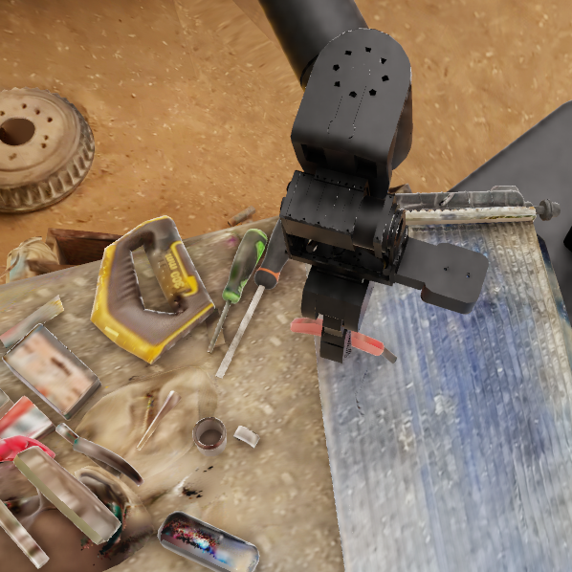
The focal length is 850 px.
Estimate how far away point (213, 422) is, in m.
0.917
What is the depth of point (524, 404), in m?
0.952
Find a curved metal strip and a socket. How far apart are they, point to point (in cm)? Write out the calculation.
Curved metal strip: at (97, 454), depth: about 88.3 cm
Socket: at (214, 435), depth: about 93.8 cm
Gap in the image plane: about 11.5 cm
Depth gap = 93.8 - 88.3 = 5.5 cm
Distance = sqrt(gap in the image plane^2 + depth gap^2) = sqrt(11.5^2 + 5.5^2) = 12.7 cm
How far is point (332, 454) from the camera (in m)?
0.893
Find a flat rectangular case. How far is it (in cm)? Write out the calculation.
Pixel: (45, 354)
Edge pixels: (20, 341), (85, 403)
Apparent size = sqrt((85 - 20)^2 + (403 - 341)^2) = 90 px
Physical size: about 9.9 cm
Distance = focal length * physical size / apparent size = 850 * 9.9 / 90 = 93.5 cm
